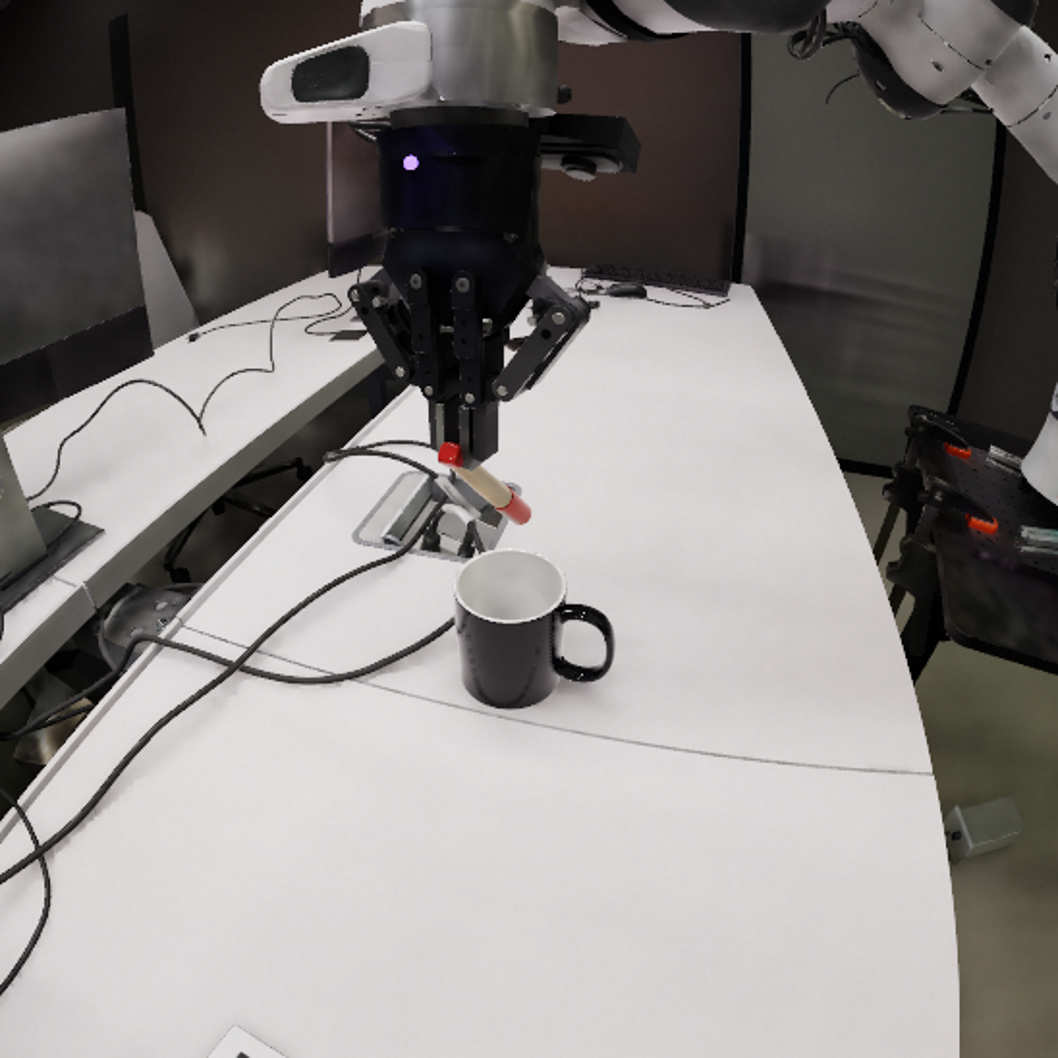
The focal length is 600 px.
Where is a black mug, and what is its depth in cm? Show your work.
Position in the image: (506, 657)
Edges: (455, 634), (607, 619)
Apparent size = √((607 − 455)² + (634 − 619)²) = 153 px
Actual size ≈ 11.0 cm
Distance = focal length × actual size / apparent size = 600 × 11.0 / 153 = 43.1 cm
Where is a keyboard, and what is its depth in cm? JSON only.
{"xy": [638, 275], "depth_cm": 172.0}
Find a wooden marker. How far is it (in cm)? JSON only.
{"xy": [479, 483], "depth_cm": 34.2}
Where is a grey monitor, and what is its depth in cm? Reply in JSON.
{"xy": [43, 278], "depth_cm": 55.2}
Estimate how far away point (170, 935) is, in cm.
28.0
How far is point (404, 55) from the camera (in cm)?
18.6
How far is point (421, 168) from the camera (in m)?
0.220
